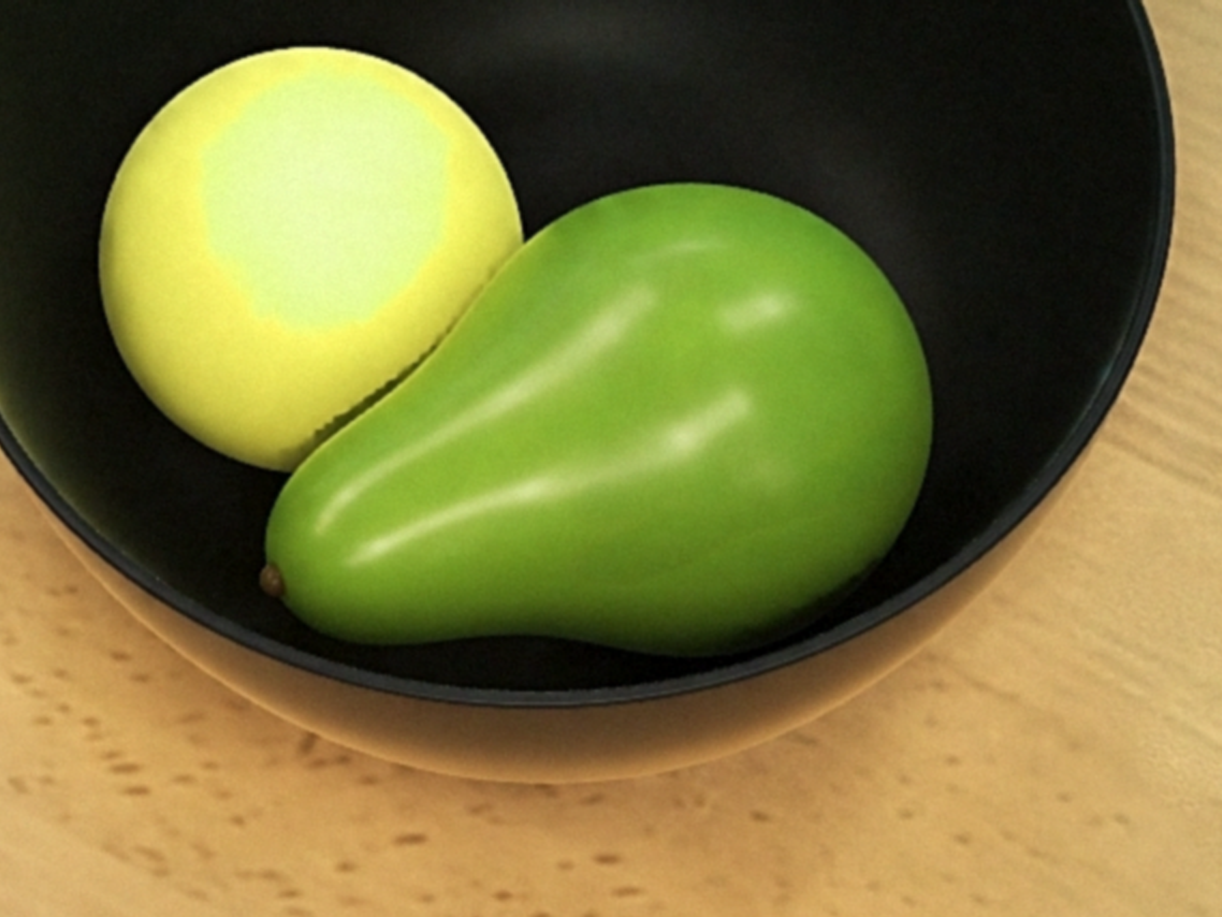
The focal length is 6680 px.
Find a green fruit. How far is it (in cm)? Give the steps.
Pixel: (681, 443)
Opposite edges: (369, 408), (932, 429)
Size in pixels = sqrt((932 - 369)^2 + (429 - 408)^2) = 563 px
True size ≈ 7.7 cm
Distance = focal length * true size / size in pixels = 6680 * 7.7 / 563 = 91.4 cm
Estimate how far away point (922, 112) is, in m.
0.966
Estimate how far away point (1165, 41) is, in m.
0.989
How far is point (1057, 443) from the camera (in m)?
0.917
